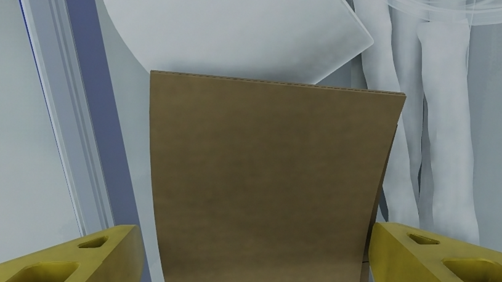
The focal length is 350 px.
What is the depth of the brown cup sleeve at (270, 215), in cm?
9.2
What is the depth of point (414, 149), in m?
0.12
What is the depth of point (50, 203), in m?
0.20
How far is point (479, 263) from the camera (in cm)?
7.1
